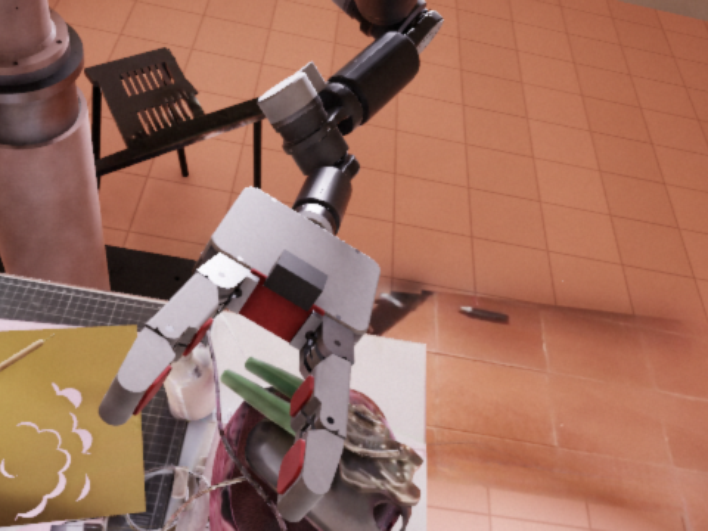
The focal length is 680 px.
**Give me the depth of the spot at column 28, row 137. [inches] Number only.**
32.4

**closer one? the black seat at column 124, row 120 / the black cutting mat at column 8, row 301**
black cutting mat

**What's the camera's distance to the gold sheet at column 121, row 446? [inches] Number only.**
27.4

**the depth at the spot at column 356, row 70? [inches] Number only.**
30.0

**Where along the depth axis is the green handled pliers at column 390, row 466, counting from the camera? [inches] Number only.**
23.8

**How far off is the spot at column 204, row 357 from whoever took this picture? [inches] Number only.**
26.6

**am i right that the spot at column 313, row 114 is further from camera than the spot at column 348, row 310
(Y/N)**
Y

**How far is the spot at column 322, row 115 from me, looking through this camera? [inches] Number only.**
28.4

